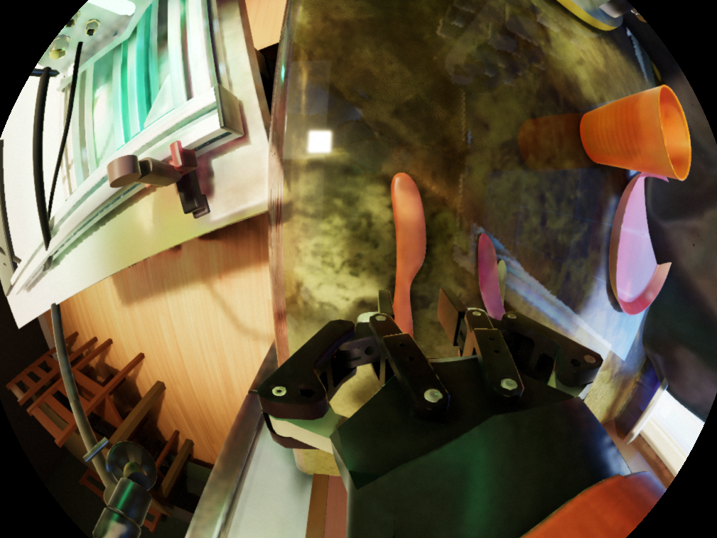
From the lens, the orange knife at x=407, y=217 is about 0.186 m away.
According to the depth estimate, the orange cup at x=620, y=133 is 0.112 m from the camera.
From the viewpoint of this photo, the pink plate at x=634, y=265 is 0.201 m away.
